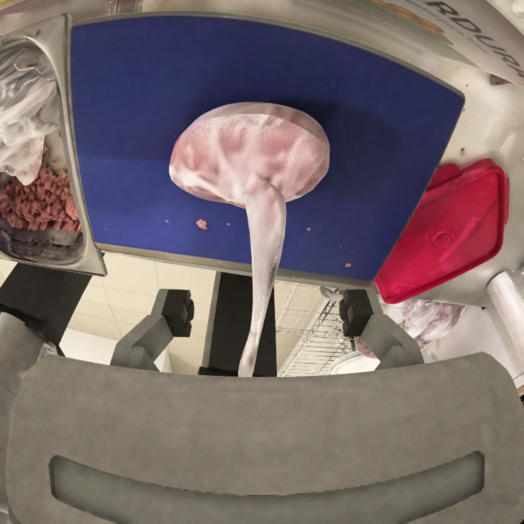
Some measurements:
### does the gripper's pointing line pass within 3 centimetres of the surface at [318, 170]
True or false?
False.

### Determine whether the surface at [332, 71] is within 40 centimetres of the end-effector fingertips. True or false?
True.

### How far must I push the gripper forward so the fingertips line up with the surface at [318, 170]? Tell me briefly.
It's 5.7 centimetres.

### You're trying to reach the surface at [185, 78]. Move left or right? Tell me briefly.
It's left for the surface at [185, 78].

### Determine the axial distance between the fingertips and the surface at [185, 78]. Tell me briefly.
Estimated 11.7 centimetres.

